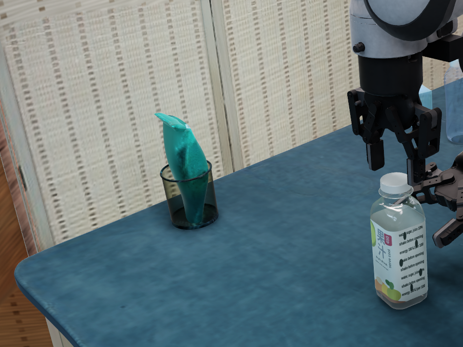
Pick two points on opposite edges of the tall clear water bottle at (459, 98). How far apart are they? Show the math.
Real size ≈ 14.6 cm
Edges: (458, 68), (462, 143)
Size in the image = √((462 - 458)² + (143 - 68)²) = 75 px
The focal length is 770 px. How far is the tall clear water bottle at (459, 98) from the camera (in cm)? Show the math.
Distance from the camera = focal length × real size / size in the image = 770 × 14.6 / 75 = 149.9 cm
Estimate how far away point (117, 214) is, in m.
1.453
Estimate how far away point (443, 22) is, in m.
0.735
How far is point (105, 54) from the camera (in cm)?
136.3
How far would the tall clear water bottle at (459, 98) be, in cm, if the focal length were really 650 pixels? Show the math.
Distance from the camera = focal length × real size / size in the image = 650 × 14.6 / 75 = 126.5 cm
